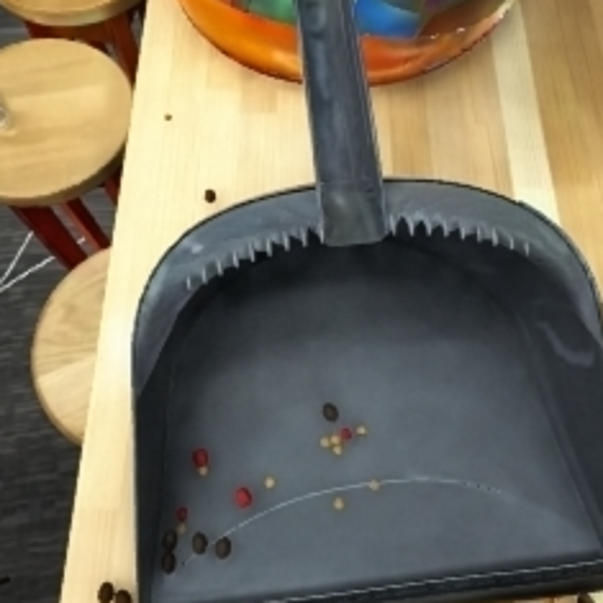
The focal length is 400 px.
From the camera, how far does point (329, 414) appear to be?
0.206 meters

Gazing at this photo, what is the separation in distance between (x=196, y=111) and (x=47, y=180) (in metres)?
0.490

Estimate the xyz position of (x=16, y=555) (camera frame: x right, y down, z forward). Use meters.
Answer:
(-0.782, 0.714, 0.941)

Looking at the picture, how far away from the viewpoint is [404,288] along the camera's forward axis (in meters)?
0.250

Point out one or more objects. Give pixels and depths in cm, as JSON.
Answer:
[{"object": "grey dustpan", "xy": [509, 373], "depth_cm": 23.2}]

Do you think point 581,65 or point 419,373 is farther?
point 581,65

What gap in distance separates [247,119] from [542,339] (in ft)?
0.776

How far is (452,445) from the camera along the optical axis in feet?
0.679

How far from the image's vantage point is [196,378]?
0.221 m

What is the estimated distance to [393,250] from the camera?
10.33 inches

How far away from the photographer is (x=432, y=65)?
319 mm

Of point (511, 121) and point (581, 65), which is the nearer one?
point (511, 121)

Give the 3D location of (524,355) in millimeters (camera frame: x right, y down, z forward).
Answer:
(127, 38, 237)

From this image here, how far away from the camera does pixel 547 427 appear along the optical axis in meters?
0.221

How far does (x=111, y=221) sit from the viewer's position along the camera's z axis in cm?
136.8

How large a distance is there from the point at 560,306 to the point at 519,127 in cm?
15.4

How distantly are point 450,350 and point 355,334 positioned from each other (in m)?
0.055
